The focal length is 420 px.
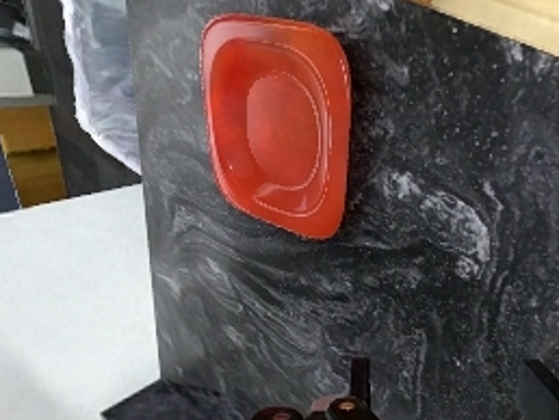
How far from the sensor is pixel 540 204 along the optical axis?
229 mm

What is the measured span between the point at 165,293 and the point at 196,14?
34.4 centimetres

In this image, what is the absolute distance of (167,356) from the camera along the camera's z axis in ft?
2.197

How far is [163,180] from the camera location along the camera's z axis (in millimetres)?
520

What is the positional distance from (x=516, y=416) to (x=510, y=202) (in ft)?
0.544

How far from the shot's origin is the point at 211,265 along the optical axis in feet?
1.653

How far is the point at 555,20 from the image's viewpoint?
0.336 m

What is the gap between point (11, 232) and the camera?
1.053 meters

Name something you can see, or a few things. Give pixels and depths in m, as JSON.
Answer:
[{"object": "red plate", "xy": [271, 176], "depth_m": 0.390}]

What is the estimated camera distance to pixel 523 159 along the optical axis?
0.233 meters

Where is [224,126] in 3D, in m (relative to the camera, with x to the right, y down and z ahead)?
(-0.036, -0.061, 0.403)

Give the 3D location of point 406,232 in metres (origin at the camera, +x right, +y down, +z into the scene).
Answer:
(0.098, 0.020, 0.303)

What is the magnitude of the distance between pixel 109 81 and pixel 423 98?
758 mm

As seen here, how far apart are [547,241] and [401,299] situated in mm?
123

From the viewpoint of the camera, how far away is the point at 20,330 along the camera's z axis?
810 millimetres
